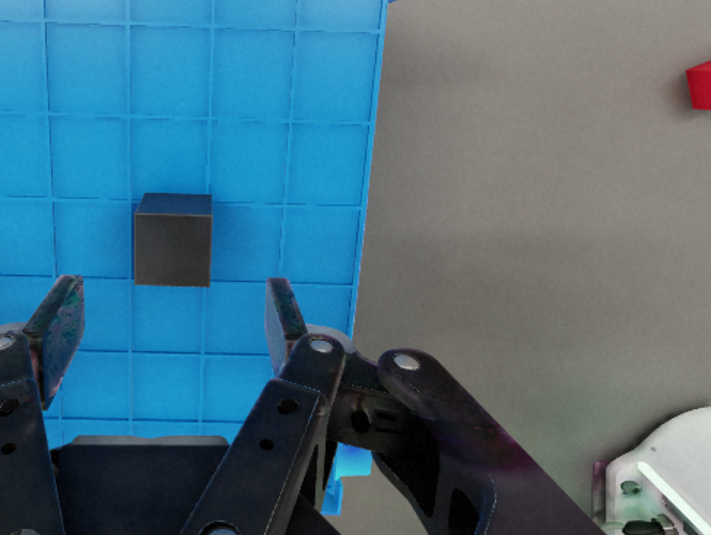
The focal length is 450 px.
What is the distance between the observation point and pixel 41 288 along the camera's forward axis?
0.681ft

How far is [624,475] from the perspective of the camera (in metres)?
0.601

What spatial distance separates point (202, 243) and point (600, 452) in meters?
0.528

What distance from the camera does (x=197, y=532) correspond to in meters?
0.066

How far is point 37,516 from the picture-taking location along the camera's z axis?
60 mm

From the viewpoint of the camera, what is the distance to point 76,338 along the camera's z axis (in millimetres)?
132

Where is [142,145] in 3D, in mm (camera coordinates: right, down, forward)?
(-108, -61, 195)

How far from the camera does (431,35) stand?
14.46 inches

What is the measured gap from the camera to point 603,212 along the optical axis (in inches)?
19.13

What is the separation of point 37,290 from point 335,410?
0.186 metres

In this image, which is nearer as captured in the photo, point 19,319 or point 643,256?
point 19,319

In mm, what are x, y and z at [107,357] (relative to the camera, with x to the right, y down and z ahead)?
(-143, 50, 237)

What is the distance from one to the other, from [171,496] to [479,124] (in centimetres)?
39.4

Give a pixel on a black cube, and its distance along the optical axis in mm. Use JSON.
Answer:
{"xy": [181, 256], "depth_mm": 190}

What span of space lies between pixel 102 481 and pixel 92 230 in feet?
0.553

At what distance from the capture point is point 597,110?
17.39 inches
